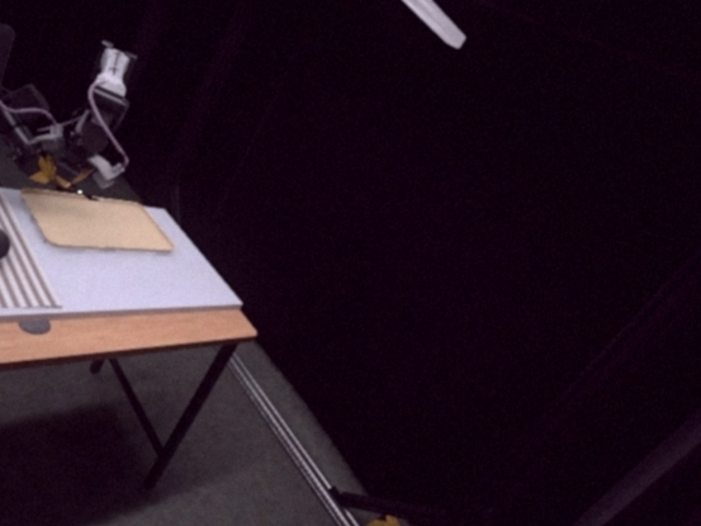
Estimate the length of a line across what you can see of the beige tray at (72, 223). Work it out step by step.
True span ~ 38.5 cm
Edge pixels: (31, 216), (167, 234)
Span in pixels = sqrt((167 - 31)**2 + (234 - 216)**2) = 137 px
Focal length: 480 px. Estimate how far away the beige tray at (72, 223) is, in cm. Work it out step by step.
Distance = focal length * true span / span in pixels = 480 * 38.5 / 137 = 134.9 cm
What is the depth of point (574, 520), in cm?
156.7
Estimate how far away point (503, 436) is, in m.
1.726
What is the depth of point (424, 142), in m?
1.947
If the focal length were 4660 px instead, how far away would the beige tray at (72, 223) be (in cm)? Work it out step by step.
Distance = focal length * true span / span in pixels = 4660 * 38.5 / 137 = 1309.6 cm
